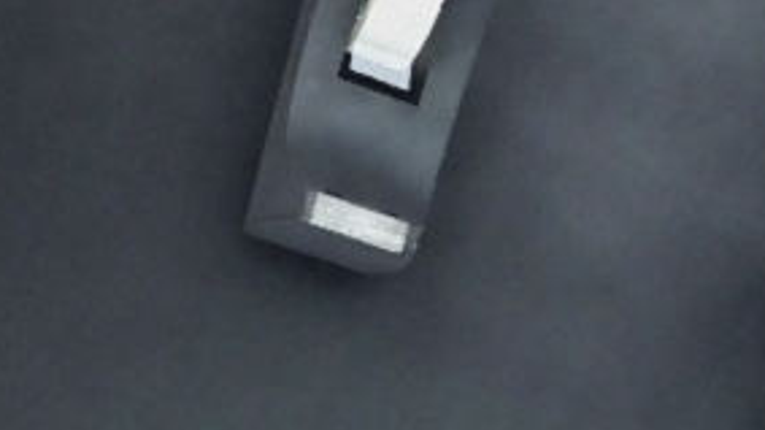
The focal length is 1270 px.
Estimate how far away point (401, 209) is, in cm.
36.3
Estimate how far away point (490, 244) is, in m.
0.427
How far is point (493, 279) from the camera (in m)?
0.423
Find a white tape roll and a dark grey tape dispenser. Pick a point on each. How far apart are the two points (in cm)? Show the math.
White tape roll: at (382, 41), depth ≈ 38.1 cm
Dark grey tape dispenser: at (331, 196), depth ≈ 34.8 cm
Offset across the image ≈ 4.6 cm
Depth offset = 38.1 - 34.8 = 3.3 cm
Total distance = sqrt(offset across the image^2 + depth offset^2) = sqrt(4.6^2 + 3.3^2) = 5.7 cm
